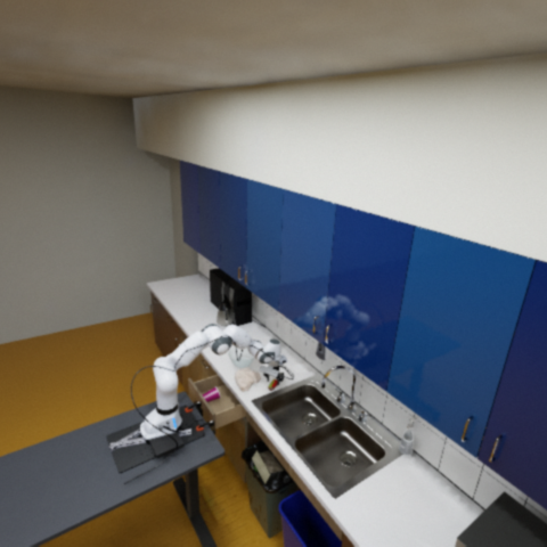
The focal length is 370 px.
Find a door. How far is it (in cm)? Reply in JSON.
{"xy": [455, 315], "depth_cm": 134.4}
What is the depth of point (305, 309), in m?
2.114
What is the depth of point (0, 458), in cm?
193.5
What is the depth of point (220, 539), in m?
2.435
